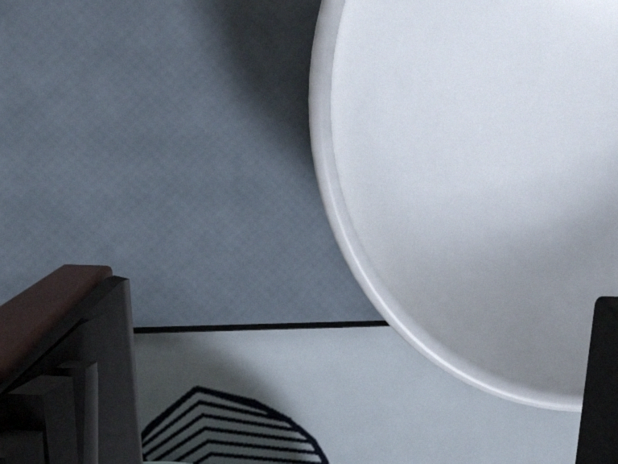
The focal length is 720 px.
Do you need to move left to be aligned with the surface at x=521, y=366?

nope

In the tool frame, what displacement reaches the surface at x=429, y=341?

1.3 cm to the right, 2.0 cm down, 6.4 cm forward

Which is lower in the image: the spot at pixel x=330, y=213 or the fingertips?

the fingertips

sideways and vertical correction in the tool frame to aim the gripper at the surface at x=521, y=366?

3.3 cm to the right, 3.1 cm down

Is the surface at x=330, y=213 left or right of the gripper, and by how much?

0.4 cm to the left

